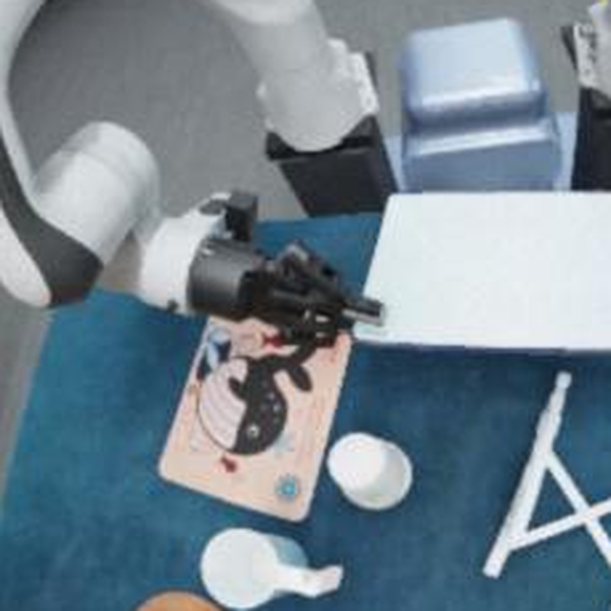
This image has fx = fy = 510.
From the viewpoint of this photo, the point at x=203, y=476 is 58 cm away.
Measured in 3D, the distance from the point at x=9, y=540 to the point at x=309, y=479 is 48 cm.
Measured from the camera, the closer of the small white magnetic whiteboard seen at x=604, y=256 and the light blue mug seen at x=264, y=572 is the small white magnetic whiteboard.
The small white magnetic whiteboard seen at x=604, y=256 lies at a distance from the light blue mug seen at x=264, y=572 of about 48 cm.
